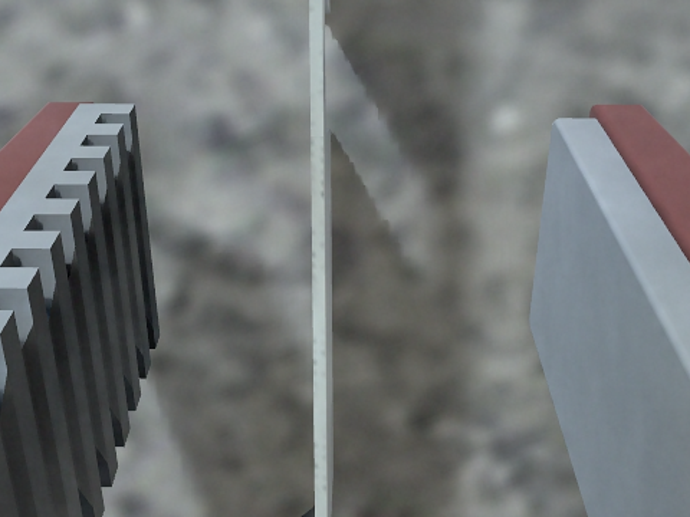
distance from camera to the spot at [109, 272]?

About 6.3 centimeters

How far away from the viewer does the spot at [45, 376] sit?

About 4.8 centimeters

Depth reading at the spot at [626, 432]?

About 5.0 centimeters

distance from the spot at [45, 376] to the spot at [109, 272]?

About 1.6 centimeters

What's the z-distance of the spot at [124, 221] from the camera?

About 6.6 centimeters

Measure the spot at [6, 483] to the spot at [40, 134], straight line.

About 2.8 centimeters

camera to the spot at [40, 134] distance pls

About 6.4 centimeters

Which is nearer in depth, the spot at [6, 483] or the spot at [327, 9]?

The spot at [6, 483]

